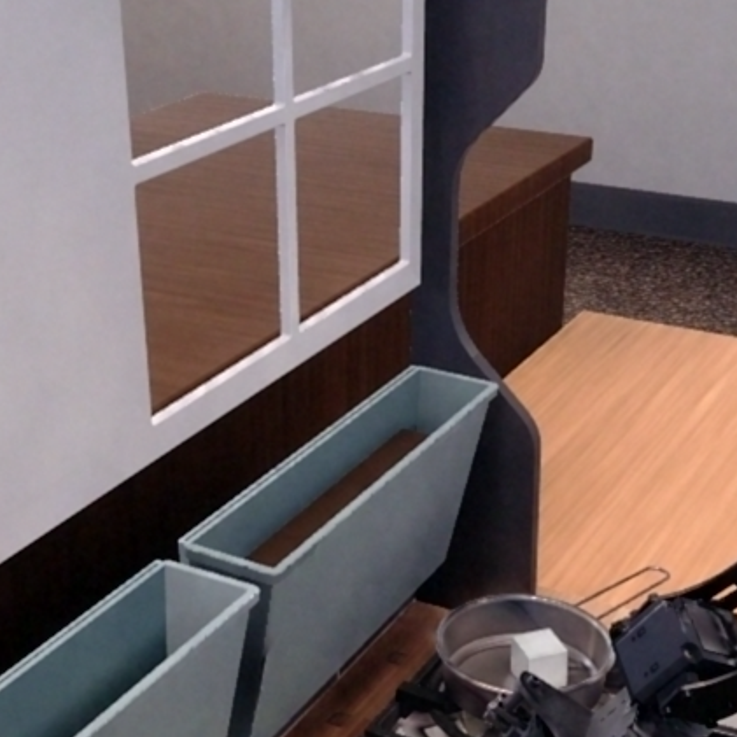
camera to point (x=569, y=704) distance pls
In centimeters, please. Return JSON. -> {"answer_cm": 61.4}
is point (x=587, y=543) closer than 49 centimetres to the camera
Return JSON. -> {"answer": false}
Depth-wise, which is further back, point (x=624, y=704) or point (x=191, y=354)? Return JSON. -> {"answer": "point (x=191, y=354)"}
